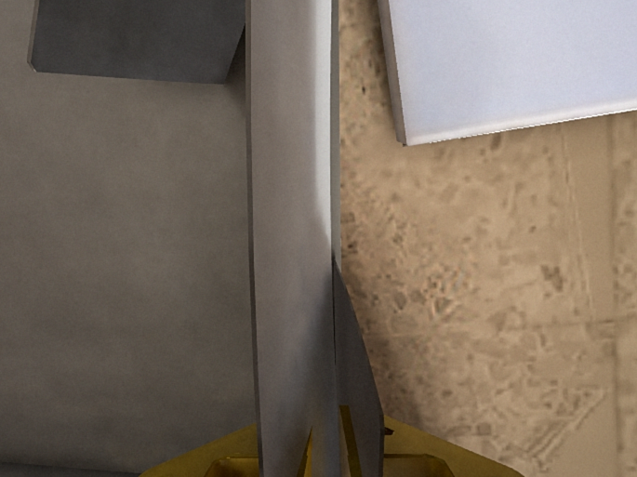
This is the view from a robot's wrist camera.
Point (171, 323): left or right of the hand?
Left.
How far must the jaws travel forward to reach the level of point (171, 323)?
About 3.6 cm.
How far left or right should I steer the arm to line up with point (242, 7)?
Left: 2.3 cm.
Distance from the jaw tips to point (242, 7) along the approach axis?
About 4.1 cm.
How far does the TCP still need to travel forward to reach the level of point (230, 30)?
About 3.8 cm.
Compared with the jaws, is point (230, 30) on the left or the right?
Left.
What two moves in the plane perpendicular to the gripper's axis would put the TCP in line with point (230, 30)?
Left: 2.5 cm, then up: 8.4 cm.
